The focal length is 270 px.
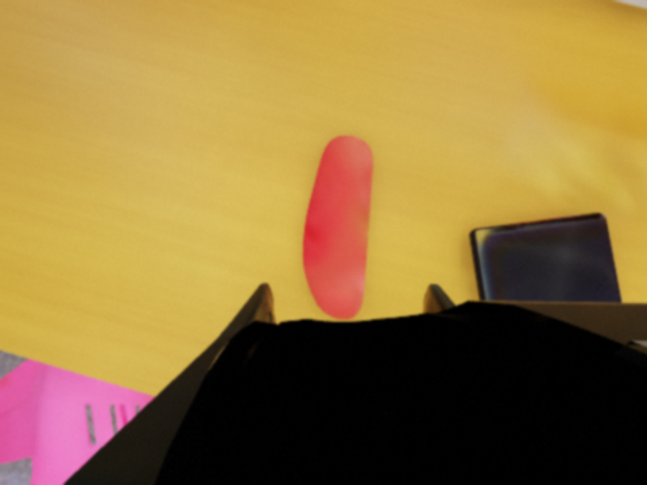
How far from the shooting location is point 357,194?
16.1 centimetres

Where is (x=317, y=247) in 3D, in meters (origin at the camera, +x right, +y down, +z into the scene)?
(-0.002, 0.002, 0.160)

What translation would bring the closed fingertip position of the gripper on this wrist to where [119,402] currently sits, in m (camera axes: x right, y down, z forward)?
(-0.306, 0.210, 0.302)

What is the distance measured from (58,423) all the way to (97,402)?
2.52 inches

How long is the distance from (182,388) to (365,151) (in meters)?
0.144

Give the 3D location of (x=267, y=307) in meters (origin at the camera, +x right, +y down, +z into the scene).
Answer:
(-0.022, 0.027, 0.116)

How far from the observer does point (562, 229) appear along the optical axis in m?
0.141

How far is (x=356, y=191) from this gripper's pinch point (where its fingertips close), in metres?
0.067

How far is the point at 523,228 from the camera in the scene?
5.64 inches

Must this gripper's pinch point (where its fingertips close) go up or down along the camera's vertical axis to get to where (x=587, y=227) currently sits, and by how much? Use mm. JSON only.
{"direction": "up", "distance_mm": 32}

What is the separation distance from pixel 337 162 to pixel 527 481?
0.519 feet

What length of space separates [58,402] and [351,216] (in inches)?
21.27

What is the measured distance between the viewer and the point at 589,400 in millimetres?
15

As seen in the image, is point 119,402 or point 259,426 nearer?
point 259,426

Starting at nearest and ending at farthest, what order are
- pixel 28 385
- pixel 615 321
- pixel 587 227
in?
pixel 615 321
pixel 587 227
pixel 28 385

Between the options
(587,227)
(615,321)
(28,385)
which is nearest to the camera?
(615,321)

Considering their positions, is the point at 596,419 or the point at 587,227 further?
the point at 587,227

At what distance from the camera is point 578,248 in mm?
140

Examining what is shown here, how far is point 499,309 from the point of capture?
1.6 centimetres

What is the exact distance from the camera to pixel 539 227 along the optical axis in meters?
0.142

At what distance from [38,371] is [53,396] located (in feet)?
0.141

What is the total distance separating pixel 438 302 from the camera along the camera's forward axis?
0.104 meters

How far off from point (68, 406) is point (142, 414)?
0.520 metres

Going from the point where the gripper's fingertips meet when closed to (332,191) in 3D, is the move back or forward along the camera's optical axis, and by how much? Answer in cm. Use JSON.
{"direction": "forward", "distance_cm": 3.9}

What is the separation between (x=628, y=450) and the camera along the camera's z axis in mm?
17

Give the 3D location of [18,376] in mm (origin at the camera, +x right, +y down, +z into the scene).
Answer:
(-409, 181, 405)
